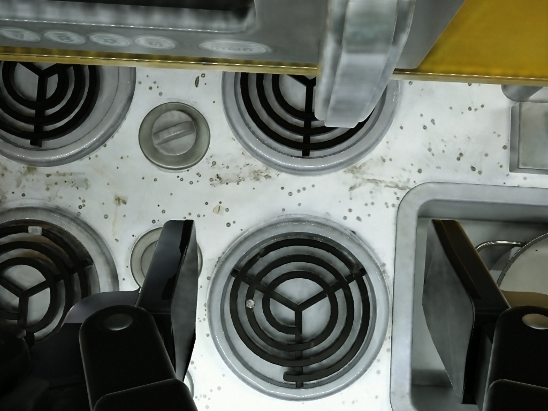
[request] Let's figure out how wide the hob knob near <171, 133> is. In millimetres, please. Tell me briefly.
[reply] 35 mm, roughly.
